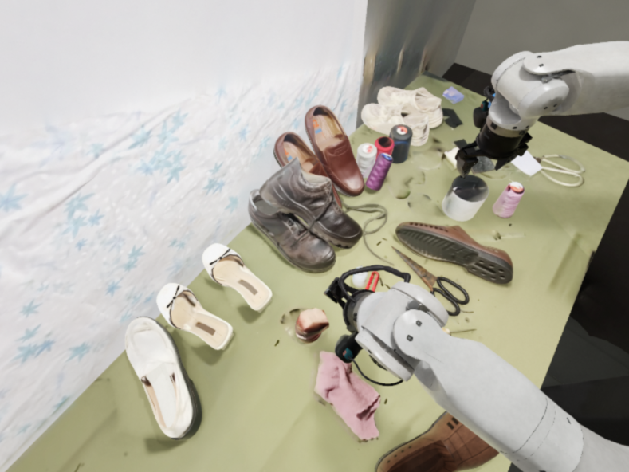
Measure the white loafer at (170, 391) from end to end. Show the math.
Physical span ≈ 28.6 cm
Edges: (137, 317), (191, 437)
Span in pixels = sqrt((191 - 137)^2 + (437 - 317)^2) = 132 px
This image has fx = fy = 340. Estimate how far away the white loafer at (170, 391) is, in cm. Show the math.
Depth = focal length * physical span / span in pixels = 340 * 28.6 / 132 = 73.7 cm
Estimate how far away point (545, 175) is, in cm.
94.9
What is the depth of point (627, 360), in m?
1.175
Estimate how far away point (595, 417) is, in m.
0.793
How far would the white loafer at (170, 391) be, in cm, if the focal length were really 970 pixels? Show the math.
Depth = focal length * physical span / span in pixels = 970 * 28.6 / 132 = 210.2 cm
